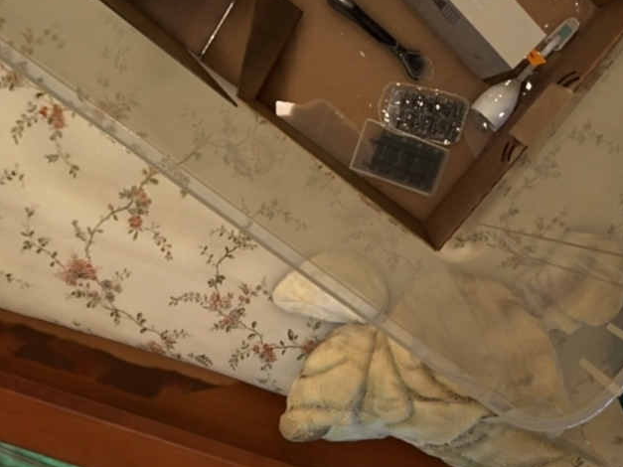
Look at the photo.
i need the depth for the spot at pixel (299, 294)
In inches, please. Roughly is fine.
Approx. 21 inches
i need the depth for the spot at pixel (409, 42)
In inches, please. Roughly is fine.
Approx. 19 inches
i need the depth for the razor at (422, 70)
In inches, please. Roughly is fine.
Approx. 19 inches
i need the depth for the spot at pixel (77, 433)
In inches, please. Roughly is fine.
Approx. 19 inches
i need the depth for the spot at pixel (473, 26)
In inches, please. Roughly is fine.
Approx. 14 inches
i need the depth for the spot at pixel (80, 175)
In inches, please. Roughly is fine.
Approx. 21 inches
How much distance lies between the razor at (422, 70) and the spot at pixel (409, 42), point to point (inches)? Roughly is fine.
Approx. 1 inch
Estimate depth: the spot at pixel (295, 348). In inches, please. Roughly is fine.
Approx. 22 inches
